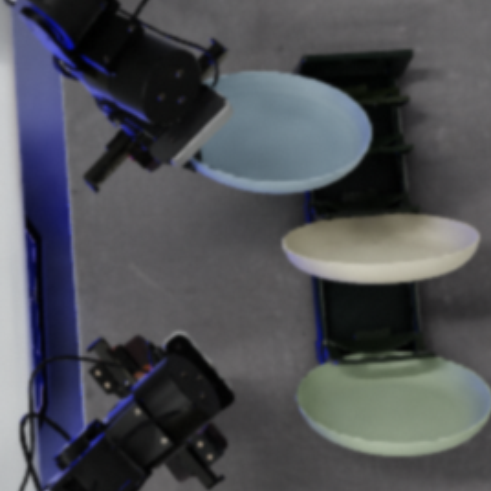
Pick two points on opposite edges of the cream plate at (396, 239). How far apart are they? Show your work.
Physical size ≈ 19.6 cm
Opposite edges: (284, 249), (475, 249)
Apparent size = 475 - 284 = 191 px
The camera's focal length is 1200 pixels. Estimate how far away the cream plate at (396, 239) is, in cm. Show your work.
Distance from the camera = focal length · physical size / apparent size = 1200 · 19.6 / 191 = 123.1 cm
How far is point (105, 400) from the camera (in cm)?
127.6
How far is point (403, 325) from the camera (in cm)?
129.3
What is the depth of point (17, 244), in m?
1.294
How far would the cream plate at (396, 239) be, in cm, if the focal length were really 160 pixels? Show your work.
Distance from the camera = focal length · physical size / apparent size = 160 · 19.6 / 191 = 16.4 cm
